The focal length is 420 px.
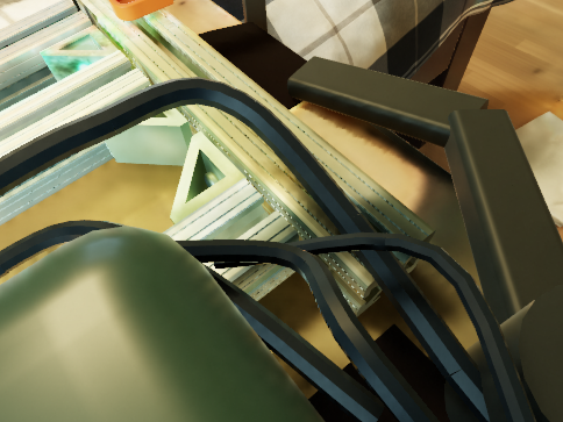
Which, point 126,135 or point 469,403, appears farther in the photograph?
point 126,135

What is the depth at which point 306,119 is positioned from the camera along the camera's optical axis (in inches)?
9.97

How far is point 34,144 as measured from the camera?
0.14m

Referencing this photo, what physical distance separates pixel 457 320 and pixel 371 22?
0.49 meters

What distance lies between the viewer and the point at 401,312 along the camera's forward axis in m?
0.15

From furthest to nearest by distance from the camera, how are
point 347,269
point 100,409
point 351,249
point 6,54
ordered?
1. point 6,54
2. point 347,269
3. point 351,249
4. point 100,409

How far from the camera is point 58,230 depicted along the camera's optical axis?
17.8 centimetres

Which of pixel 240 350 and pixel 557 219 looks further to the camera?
pixel 557 219

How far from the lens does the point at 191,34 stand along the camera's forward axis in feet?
0.79

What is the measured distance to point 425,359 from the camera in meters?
0.18

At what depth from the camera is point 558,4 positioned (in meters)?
1.46

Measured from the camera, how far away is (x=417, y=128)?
0.21 metres

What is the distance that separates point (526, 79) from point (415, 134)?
129.3 centimetres

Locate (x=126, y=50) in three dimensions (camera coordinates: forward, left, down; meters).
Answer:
(0.243, 0.094, -0.097)

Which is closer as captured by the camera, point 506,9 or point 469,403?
point 469,403

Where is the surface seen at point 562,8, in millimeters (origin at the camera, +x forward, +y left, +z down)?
(1446, -918, -666)

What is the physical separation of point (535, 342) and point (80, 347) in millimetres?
112

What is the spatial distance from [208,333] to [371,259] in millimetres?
95

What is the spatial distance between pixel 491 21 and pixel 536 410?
1609 millimetres

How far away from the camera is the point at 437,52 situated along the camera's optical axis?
0.84 meters

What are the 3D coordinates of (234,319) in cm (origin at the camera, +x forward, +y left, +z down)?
(7.4, 0.8, 1.9)

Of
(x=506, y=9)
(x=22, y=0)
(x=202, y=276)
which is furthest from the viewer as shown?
(x=506, y=9)

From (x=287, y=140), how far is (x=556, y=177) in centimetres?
113.7
